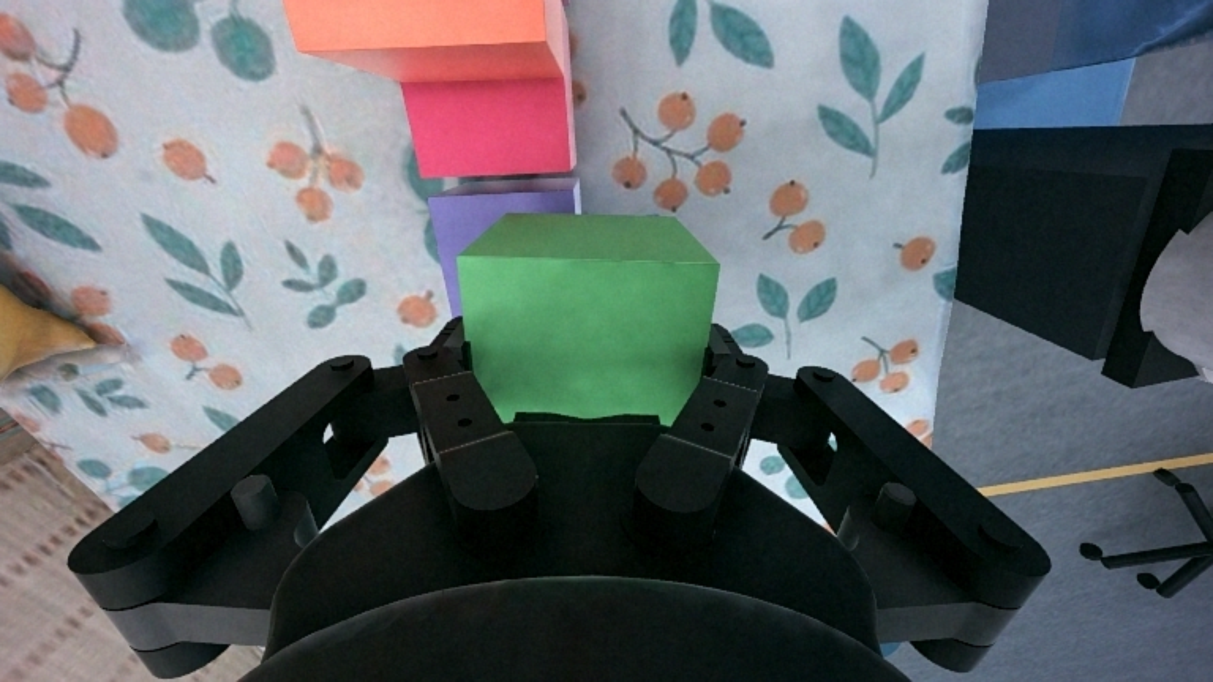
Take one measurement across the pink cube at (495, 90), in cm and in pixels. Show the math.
Actual size ≈ 7.4 cm
Opposite edges: (402, 97), (571, 86)
Size in pixels = √((571 - 402)² + (97 - 86)²) = 169 px
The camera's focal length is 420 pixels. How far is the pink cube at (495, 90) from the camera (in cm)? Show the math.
Distance from the camera = focal length · actual size / size in pixels = 420 · 7.4 / 169 = 18.4 cm
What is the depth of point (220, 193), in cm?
26.2
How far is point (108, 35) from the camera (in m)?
0.23
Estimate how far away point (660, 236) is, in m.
0.14
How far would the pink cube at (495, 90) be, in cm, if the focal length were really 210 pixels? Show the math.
Distance from the camera = focal length · actual size / size in pixels = 210 · 7.4 / 169 = 9.2 cm
